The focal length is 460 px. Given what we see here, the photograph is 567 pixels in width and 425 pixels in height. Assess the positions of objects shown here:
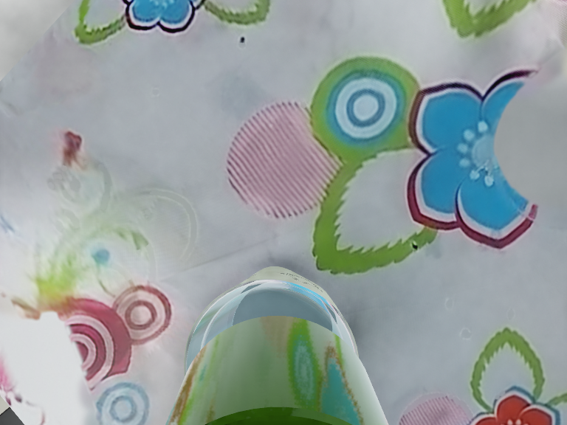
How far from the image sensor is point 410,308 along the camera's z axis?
24.1 cm

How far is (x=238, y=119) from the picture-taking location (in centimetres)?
25.0

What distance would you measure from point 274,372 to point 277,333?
0.020 m

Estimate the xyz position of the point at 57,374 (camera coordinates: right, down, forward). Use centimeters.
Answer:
(-12.3, 8.8, 25.1)

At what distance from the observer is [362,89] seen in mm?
247

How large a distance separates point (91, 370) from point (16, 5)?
46.3 cm

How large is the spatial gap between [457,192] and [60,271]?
21.8cm

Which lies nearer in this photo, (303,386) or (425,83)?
(303,386)

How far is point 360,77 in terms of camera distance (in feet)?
0.811

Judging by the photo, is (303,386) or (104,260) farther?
(104,260)

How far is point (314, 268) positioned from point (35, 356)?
16.0 cm

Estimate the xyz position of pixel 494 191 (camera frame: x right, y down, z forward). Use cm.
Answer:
(11.0, -1.1, 24.1)

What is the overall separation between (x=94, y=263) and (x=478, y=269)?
0.205 meters

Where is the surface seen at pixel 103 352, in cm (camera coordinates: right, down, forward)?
(-9.7, 7.6, 25.0)

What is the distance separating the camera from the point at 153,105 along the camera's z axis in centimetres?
25.4

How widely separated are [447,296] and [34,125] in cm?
24.3

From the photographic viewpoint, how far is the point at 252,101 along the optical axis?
0.250 meters

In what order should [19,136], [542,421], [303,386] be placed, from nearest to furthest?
[303,386], [542,421], [19,136]

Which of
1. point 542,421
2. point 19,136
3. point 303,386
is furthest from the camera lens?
point 19,136

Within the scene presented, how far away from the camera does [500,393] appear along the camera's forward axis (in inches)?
9.30

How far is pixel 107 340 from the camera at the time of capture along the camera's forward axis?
0.820ft

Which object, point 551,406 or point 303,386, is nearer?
point 303,386

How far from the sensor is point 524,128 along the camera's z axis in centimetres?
24.1
